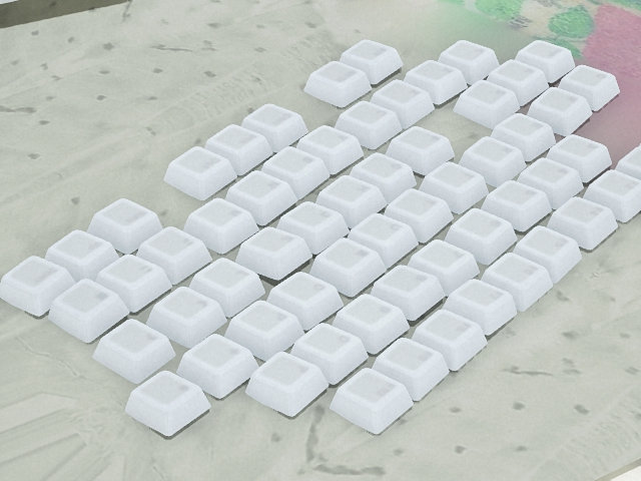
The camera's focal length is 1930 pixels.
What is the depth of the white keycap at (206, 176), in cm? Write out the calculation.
Actual size ≈ 1.7 cm
Edge pixels: (174, 160), (225, 185)
Apparent size = √((225 - 174)² + (185 - 160)²) = 57 px
Distance from the camera = focal length · actual size / apparent size = 1930 · 1.7 / 57 = 57.6 cm
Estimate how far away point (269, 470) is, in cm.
47.4
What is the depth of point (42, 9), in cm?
63.6
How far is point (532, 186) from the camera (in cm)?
57.3
